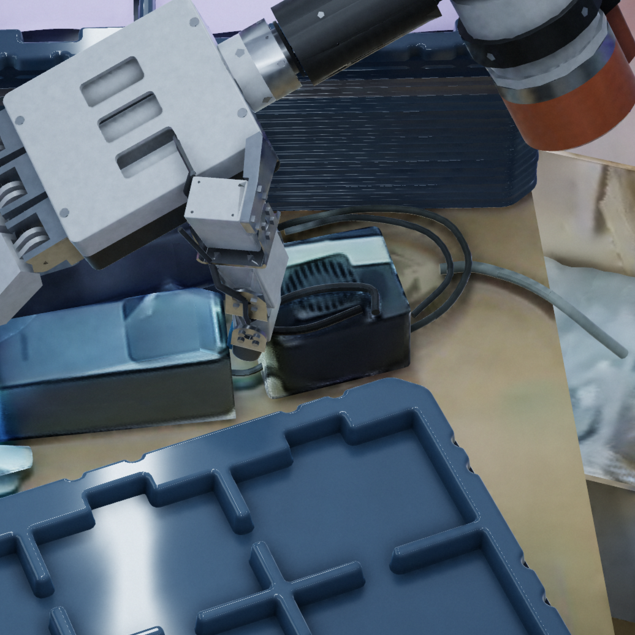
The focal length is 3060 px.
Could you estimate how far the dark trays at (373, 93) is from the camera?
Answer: 1.75 metres.
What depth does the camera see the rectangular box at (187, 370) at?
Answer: 1.67 metres.
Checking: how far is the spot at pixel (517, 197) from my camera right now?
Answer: 1.82 metres.
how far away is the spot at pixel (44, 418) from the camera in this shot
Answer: 1.69 metres.
